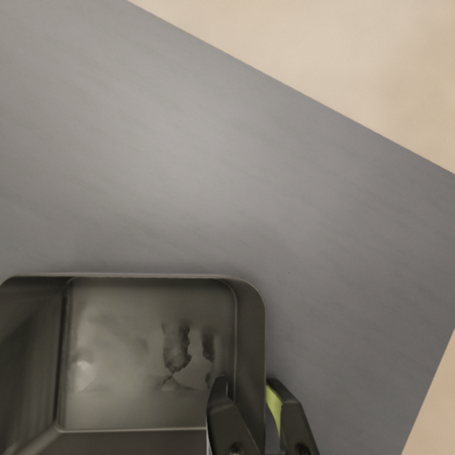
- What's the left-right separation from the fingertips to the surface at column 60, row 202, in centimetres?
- left 11.8 cm
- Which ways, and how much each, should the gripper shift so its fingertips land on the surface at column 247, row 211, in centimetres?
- right 0.7 cm, then up 9.7 cm, then forward 3.5 cm
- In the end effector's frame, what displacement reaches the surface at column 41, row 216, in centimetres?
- left 13.0 cm, then up 9.3 cm, then forward 2.8 cm
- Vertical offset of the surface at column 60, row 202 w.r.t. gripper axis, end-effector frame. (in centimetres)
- up 10.2 cm
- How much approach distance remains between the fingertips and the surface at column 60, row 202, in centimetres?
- about 3.0 cm
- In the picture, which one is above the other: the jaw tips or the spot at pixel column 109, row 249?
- the spot at pixel column 109, row 249
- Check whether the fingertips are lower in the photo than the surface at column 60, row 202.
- yes
